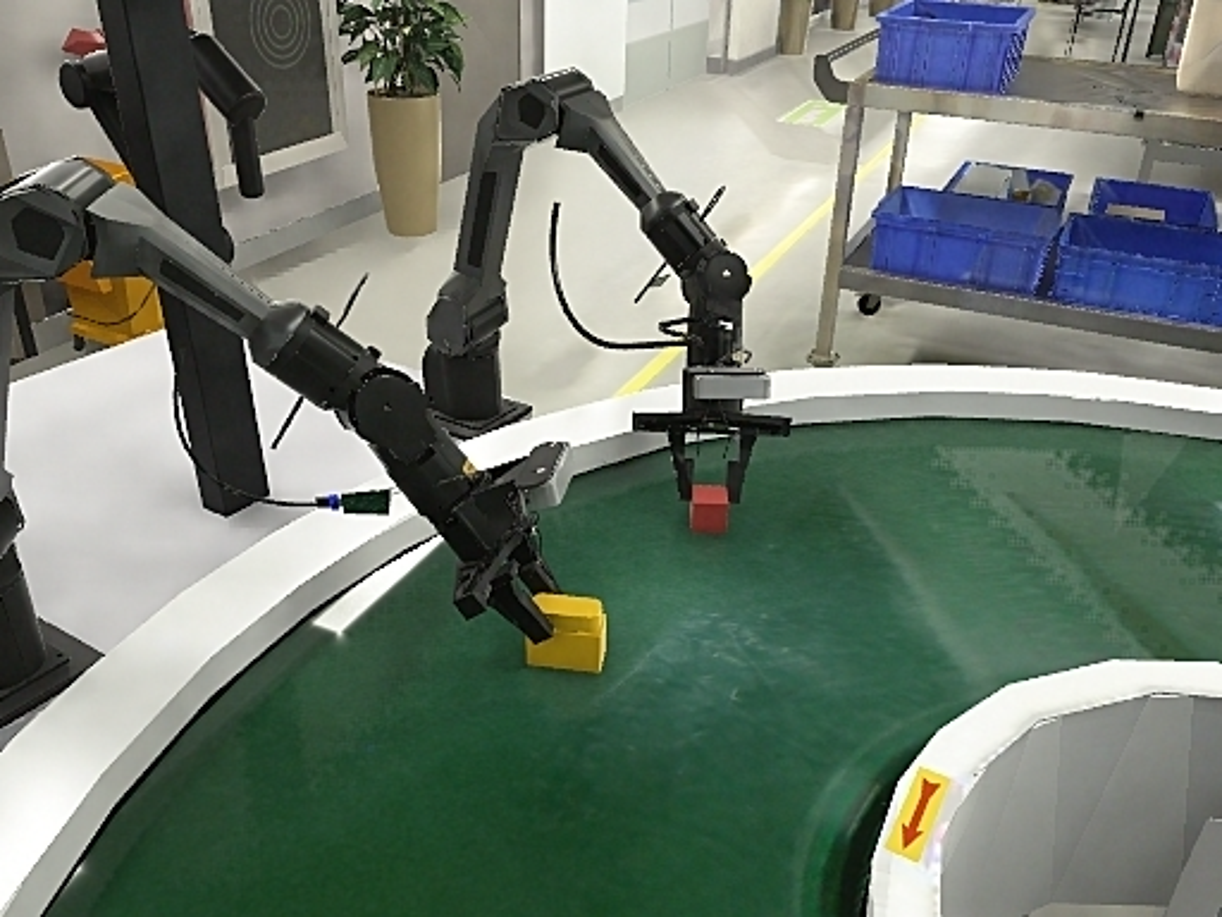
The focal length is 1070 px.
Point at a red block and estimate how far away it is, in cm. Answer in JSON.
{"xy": [705, 512], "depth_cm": 108.1}
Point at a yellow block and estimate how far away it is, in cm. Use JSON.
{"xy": [581, 631], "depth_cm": 88.3}
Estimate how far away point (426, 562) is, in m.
1.036
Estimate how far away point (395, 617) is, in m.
0.960
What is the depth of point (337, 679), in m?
0.886
